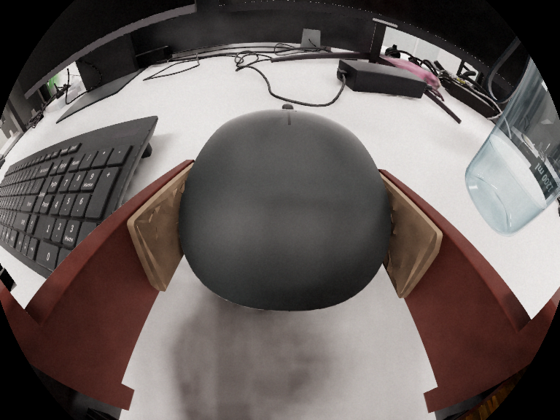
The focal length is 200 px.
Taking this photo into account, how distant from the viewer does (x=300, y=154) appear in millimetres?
54

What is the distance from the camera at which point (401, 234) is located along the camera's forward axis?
0.157ft

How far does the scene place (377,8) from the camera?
0.178m

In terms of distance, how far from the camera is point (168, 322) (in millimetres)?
74

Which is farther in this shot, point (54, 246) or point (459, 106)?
point (459, 106)

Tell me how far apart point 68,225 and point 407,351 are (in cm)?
20.7

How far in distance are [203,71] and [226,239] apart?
0.336 metres

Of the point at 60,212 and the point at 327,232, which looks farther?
the point at 60,212

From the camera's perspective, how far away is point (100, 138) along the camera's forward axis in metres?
0.117

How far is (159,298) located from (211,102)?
0.192 metres

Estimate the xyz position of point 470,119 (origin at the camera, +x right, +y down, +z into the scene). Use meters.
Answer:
(0.391, -0.186, 0.253)

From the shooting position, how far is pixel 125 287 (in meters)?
0.031

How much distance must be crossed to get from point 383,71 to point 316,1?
17.8cm

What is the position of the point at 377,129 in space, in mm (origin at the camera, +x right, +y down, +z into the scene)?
(93, -77, 167)

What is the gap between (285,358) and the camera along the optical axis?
69 mm

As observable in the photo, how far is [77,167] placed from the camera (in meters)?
0.101

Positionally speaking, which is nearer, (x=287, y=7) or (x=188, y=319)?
(x=188, y=319)
